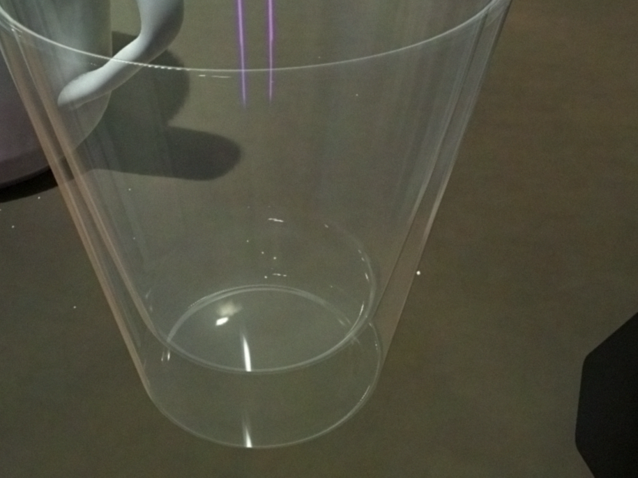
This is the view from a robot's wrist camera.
Operator: Tell me the horizontal and vertical moves to align the end effector with the point at (x=434, y=463). (in centimetres) Tell me briefly.
Robot: Shift it 2.9 cm right and 3.7 cm down.
Operator: what's the side-to-side gap from the fingers to the point at (x=585, y=320)
(in centimetres) Tell me briefly.
Robot: 6.7 cm right or so.
Operator: How far is it, along the gripper's heading, from the fingertips to the point at (x=47, y=365), in centimetres? Tell me briefly.
Robot: Estimated 6.6 cm.
Operator: Say the depth of the point at (x=585, y=320). (in centimetres) Tell me briefly.
Robot: Roughly 17.8 cm from the viewpoint.
Operator: which way to nudge the arm for the point at (x=47, y=365), left or right
Tell me briefly.
Robot: That's left.
